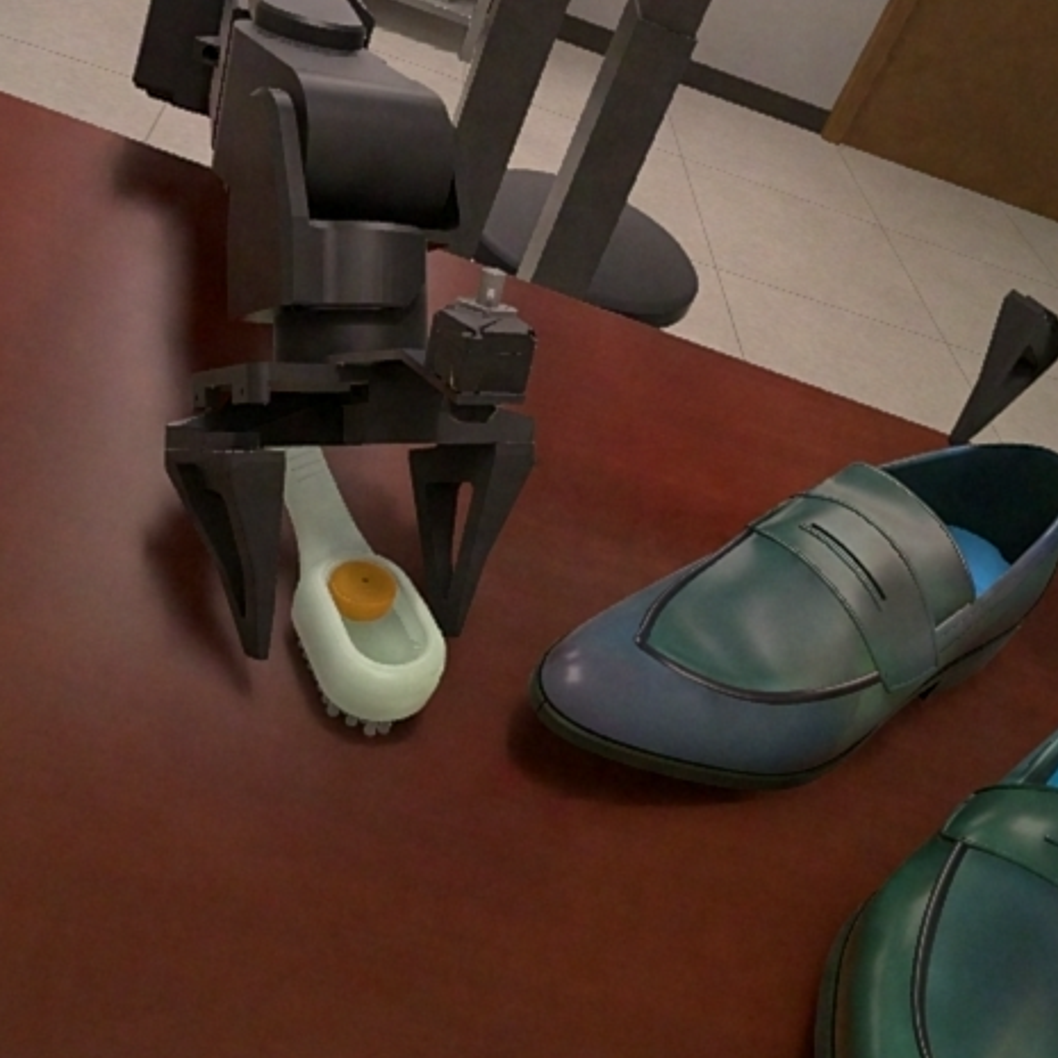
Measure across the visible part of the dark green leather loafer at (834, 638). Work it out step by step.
True span ≈ 10.0 cm
Edges: (760, 516), (885, 721)
Span in the image = √((885 − 760)² + (721 − 516)²) = 240 px
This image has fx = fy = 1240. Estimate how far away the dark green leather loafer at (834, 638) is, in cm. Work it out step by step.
Depth = focal length × true span ÷ span in the image = 1240 × 10.0 ÷ 240 = 51.7 cm
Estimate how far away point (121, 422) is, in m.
0.535
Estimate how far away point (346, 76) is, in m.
0.447
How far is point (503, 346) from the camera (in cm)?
37.5
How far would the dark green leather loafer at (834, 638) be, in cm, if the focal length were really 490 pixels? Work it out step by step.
Depth = focal length × true span ÷ span in the image = 490 × 10.0 ÷ 240 = 20.4 cm
